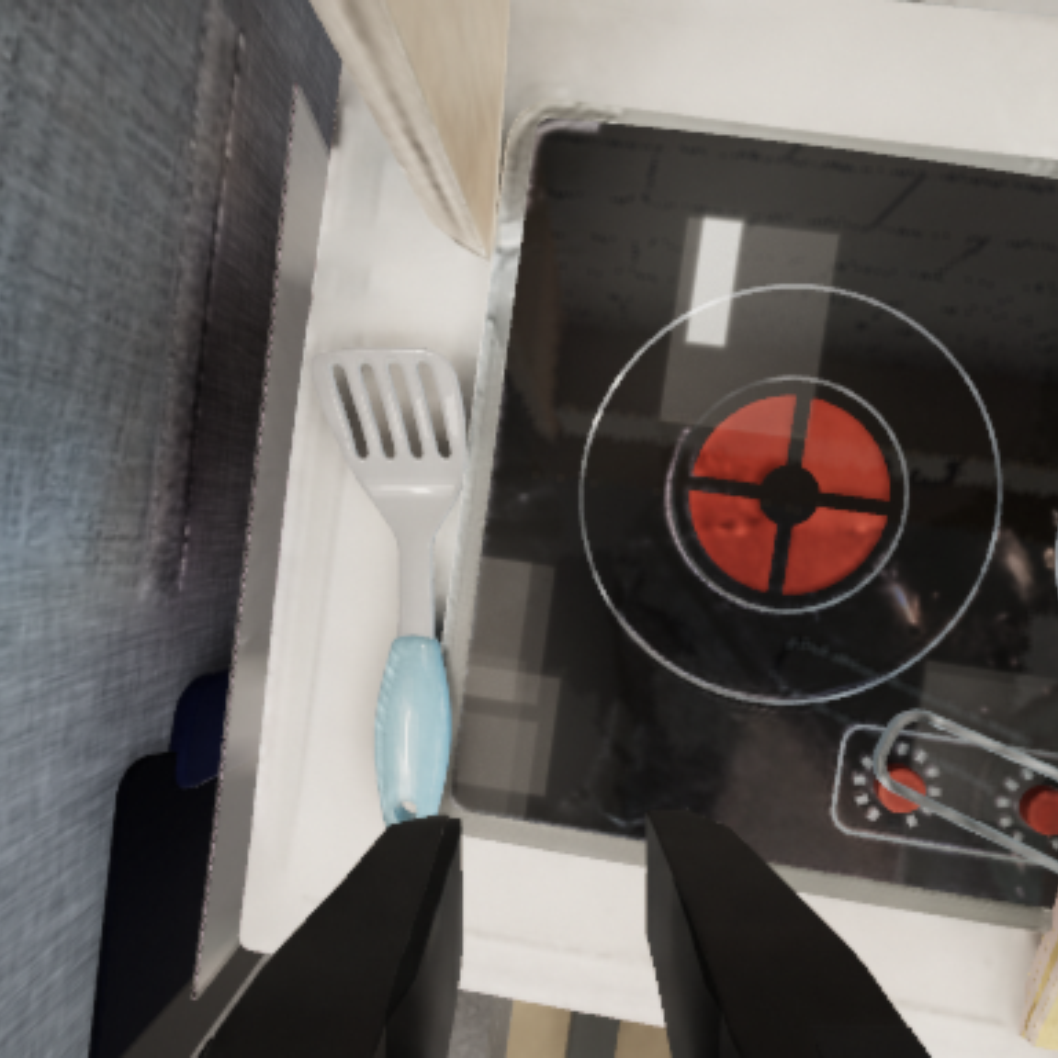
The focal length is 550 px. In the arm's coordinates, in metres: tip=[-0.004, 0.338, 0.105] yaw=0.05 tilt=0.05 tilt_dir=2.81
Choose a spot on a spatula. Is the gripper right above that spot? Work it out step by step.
Spatula: at (425, 502)
Where the gripper would land: (572, 729)
Error right in the picture: about -0.040 m
Error up in the picture: about 0.061 m
Picture right, in the arm's axes = (cos(yaw), sin(yaw)) = (cos(0.05), sin(0.05)) = (0.999, 0.050)
Picture up, in the arm's axes = (-sin(yaw), cos(yaw)) = (-0.050, 0.999)
Move = error right * picture right + error up * picture up = -0.040 * (0.999, 0.050) + 0.061 * (-0.050, 0.999) = (-0.043, 0.059) m
Target = tip + move = (-0.004, 0.338) + (-0.043, 0.059) = (-0.047, 0.397) m
Length of the move = sqrt((-0.043)^2 + 0.059^2) = 0.073 m
Lined up (within 0.02 m)? 0.073 >= 0.02, so no
